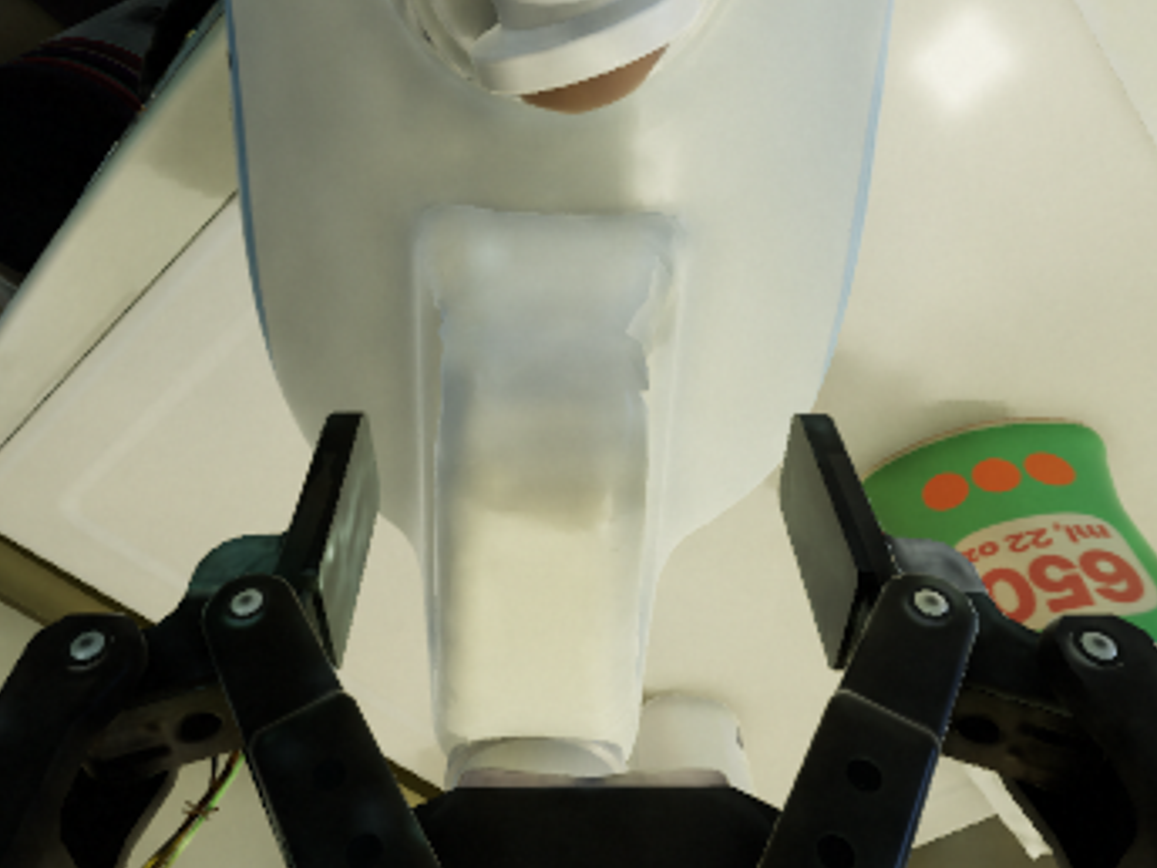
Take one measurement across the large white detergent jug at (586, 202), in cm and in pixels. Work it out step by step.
Actual size: about 14.6 cm
Edge pixels: (238, 196), (867, 208)
Size in the image = sqrt((867 - 238)^2 + (208 - 196)^2) = 629 px
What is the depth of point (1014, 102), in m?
0.37
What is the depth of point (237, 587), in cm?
11.8
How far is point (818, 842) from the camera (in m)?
0.09
